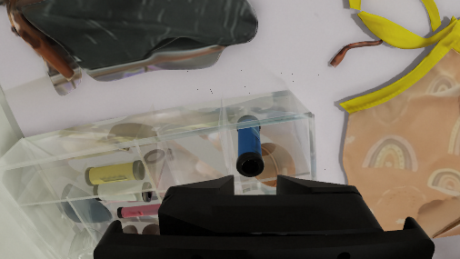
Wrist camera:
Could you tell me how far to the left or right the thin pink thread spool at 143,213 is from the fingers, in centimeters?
Something like 10.3 centimeters left.
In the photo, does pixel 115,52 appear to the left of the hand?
Yes
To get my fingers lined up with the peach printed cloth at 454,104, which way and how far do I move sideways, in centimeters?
About 17.5 centimeters right.
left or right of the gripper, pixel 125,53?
The answer is left.
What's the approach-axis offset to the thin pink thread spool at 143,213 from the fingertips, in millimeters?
Roughly 85 millimeters.
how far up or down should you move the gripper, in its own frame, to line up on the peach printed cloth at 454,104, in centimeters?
It's 4.2 centimeters up in the gripper's frame.
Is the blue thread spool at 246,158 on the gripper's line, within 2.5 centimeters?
Yes
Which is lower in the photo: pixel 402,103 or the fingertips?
The fingertips are lower in the photo.
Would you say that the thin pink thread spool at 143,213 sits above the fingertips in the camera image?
No.
